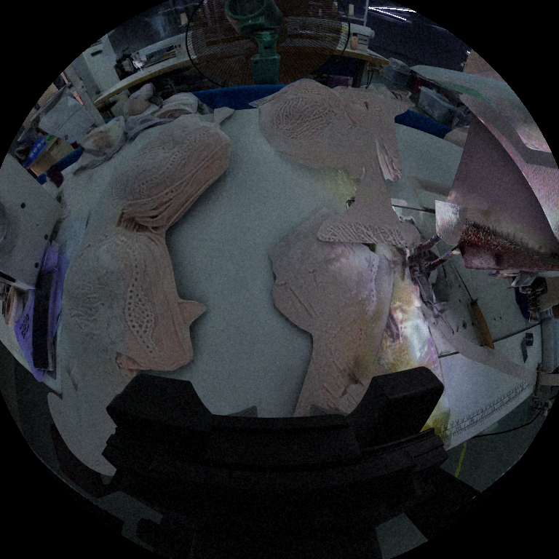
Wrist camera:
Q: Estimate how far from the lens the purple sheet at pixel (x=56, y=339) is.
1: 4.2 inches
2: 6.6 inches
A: 2
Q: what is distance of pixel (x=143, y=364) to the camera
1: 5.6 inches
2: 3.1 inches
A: 1
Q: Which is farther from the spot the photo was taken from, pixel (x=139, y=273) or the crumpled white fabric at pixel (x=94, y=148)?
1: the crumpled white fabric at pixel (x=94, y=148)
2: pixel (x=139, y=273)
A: 1
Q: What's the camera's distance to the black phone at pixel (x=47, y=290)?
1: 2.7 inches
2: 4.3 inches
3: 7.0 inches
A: 3
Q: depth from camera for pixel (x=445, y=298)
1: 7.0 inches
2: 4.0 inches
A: 1
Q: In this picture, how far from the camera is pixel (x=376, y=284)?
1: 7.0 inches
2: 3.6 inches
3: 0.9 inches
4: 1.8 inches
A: 1
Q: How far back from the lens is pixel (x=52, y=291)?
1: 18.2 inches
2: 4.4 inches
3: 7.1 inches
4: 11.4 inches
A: 3
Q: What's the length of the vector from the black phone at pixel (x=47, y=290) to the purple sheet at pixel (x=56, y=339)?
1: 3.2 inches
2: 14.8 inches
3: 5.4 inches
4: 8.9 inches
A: 1
